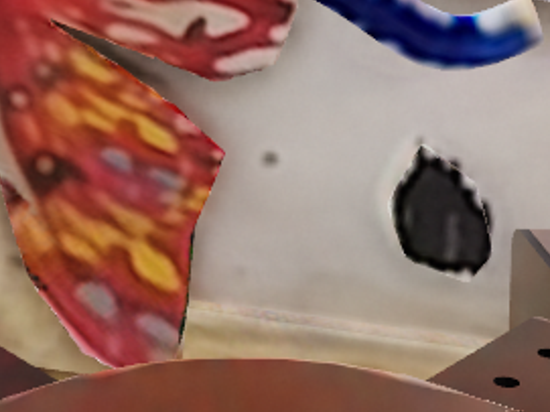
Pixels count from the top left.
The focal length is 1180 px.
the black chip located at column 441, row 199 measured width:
0.026 meters
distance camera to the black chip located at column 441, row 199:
0.262 meters
